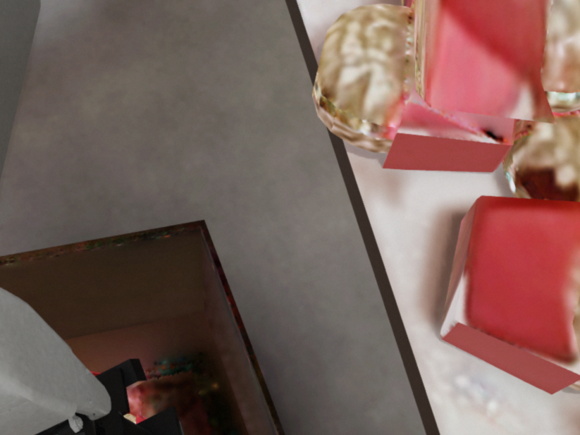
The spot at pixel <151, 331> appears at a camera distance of 102.0 cm.
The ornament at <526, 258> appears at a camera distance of 34.9 cm.
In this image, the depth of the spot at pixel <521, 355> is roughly 34.2 cm.
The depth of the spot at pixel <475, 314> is 34.2 cm.
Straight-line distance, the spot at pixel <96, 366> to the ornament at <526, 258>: 74.0 cm.
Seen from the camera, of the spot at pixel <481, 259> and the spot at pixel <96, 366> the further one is the spot at pixel <96, 366>.
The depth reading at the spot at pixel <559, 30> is 33.5 cm.
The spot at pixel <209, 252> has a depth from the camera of 76.9 cm.
